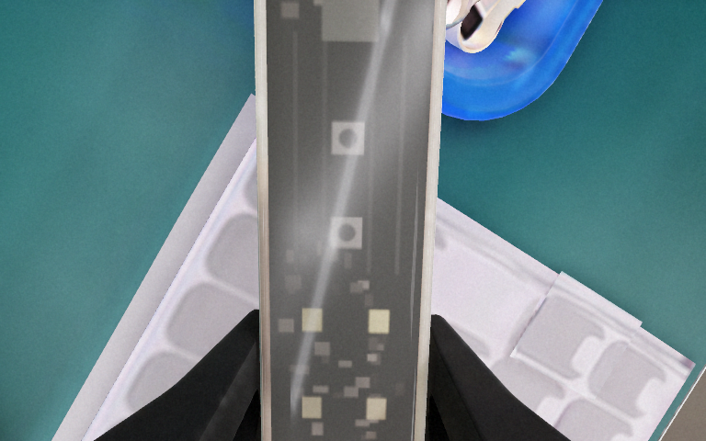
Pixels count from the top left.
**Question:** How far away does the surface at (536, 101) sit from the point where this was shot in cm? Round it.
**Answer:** Looks like 22 cm.

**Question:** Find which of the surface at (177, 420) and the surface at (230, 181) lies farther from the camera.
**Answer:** The farther one is the surface at (230, 181).

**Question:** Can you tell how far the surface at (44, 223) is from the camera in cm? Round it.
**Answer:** It's roughly 19 cm from the lens.

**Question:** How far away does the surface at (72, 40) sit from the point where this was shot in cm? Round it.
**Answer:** The depth is 19 cm.

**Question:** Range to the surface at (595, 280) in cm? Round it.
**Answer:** The surface at (595, 280) sits about 24 cm away.

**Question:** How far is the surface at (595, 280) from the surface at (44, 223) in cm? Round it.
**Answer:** Estimated: 20 cm.

